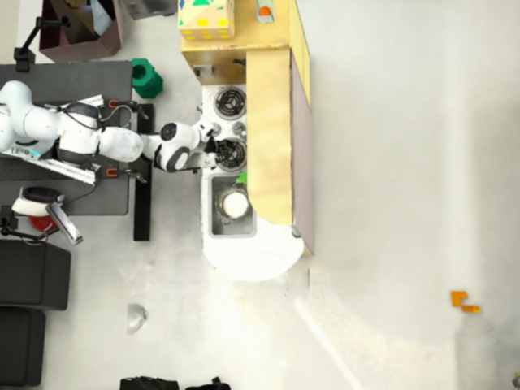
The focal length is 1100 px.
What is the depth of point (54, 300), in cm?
461.2
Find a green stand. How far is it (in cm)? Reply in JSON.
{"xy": [144, 84], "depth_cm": 471.5}
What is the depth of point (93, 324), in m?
4.79
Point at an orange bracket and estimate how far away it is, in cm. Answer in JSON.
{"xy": [467, 309], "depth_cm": 459.1}
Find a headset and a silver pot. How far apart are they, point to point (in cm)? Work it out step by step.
Headset: pixel (30, 205), depth ≈ 401.3 cm
Silver pot: pixel (231, 204), depth ≈ 428.6 cm
Difference across the image ≈ 72.5 cm
Depth difference = 428.6 - 401.3 = 27.3 cm
Total distance = √(difference across the image² + depth difference²) = √(72.5² + 27.3²) = 77.5 cm
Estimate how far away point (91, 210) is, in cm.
413.8
